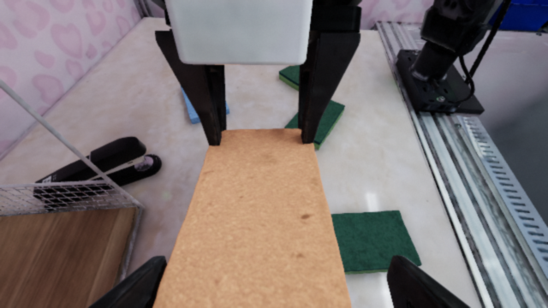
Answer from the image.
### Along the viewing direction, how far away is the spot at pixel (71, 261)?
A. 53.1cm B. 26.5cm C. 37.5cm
B.

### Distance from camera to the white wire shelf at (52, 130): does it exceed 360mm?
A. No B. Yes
A.

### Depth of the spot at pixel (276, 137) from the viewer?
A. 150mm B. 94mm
A.

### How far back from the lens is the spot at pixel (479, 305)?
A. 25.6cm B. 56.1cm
A.

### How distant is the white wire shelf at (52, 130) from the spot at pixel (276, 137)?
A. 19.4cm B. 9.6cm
A.

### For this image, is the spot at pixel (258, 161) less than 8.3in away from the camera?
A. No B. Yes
B.

